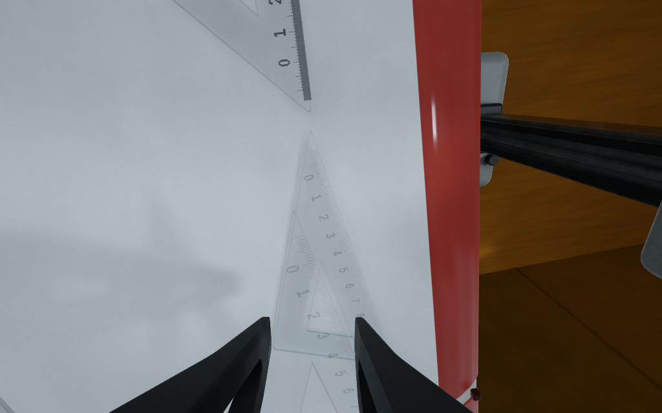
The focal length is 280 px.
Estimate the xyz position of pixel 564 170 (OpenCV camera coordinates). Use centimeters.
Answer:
(45.9, -7.0, 55.6)

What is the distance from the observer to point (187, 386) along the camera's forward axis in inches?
2.30

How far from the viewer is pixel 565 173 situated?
0.554 m

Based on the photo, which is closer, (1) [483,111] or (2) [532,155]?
(2) [532,155]

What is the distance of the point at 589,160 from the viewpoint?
0.503 metres

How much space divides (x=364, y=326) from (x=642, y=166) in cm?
58.9

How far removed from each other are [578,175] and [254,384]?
66.3cm

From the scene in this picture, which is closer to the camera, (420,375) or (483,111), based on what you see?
(420,375)

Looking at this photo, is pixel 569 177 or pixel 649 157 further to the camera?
pixel 569 177

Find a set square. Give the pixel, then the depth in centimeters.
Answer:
(280, 39), 10.5 centimeters

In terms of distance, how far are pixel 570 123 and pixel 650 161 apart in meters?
0.195

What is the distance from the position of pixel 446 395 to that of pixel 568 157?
0.670 m

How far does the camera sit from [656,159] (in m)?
0.418

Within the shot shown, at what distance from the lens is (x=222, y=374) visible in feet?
0.210

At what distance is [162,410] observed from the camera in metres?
0.051

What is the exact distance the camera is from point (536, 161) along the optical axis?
625 mm

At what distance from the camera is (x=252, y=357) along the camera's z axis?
85mm

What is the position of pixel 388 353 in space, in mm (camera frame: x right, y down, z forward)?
(15, 39, 74)
